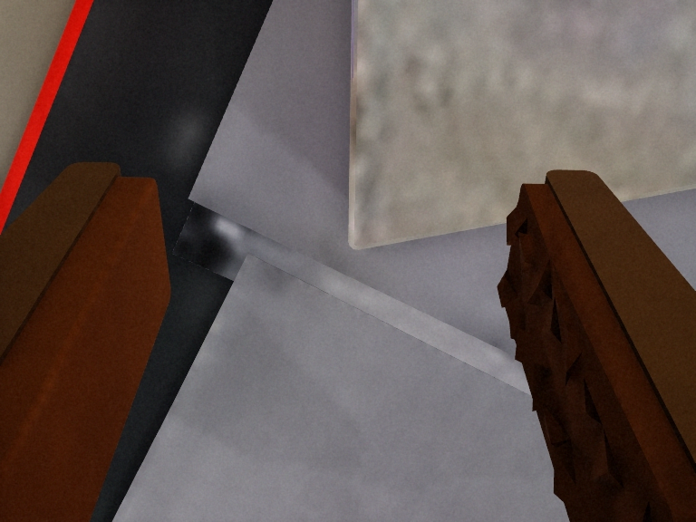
Query: What distance separates the surface at (626, 177) from the camera? Reply in plain English.
Result: Somewhere near 9.9 centimetres.
Query: i need the depth for the surface at (238, 143)
Reply in plain English.
Result: Estimated at 12.9 centimetres.
Query: Is the surface at (131, 510) less than 10 centimetres away from where the picture was taken?
Result: No.
